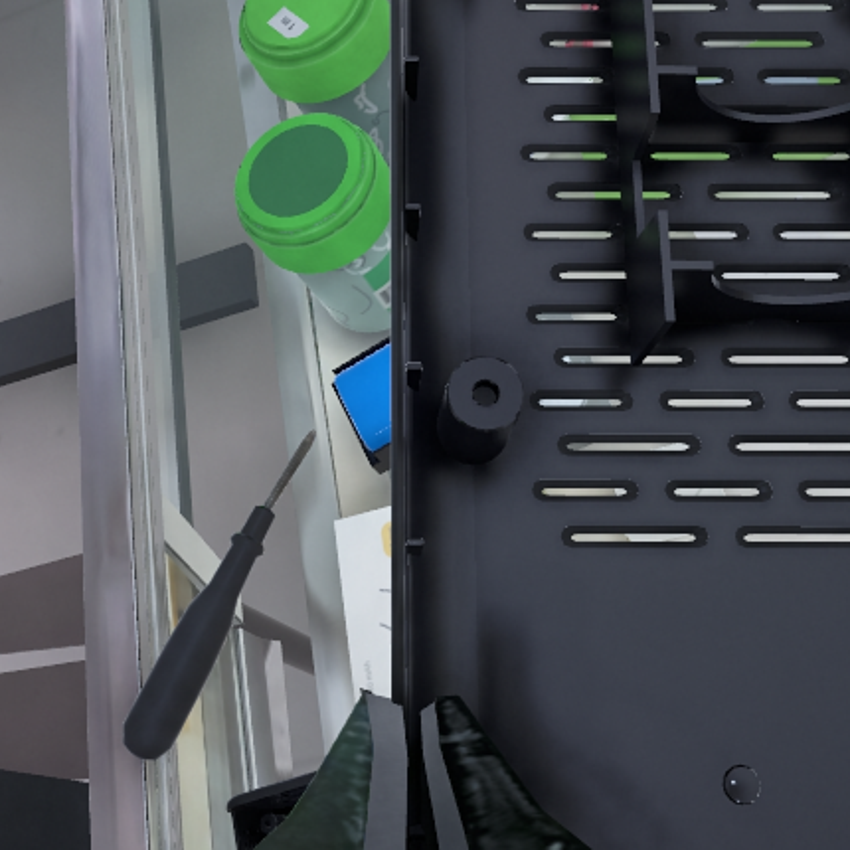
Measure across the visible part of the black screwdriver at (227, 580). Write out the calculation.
Actual span ≈ 13.3 cm
Opposite edges: (136, 756), (302, 438)
Span in the image = √((302 - 136)² + (756 - 438)²) = 359 px
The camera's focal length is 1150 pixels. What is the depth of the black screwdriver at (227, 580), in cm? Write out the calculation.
Depth = focal length × actual span / span in the image = 1150 × 13.3 / 359 = 42.6 cm
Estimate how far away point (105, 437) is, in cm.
49.9
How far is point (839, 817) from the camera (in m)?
0.138
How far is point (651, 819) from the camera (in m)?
0.137
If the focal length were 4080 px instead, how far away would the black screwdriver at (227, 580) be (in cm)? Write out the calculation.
Depth = focal length × actual span / span in the image = 4080 × 13.3 / 359 = 151.2 cm
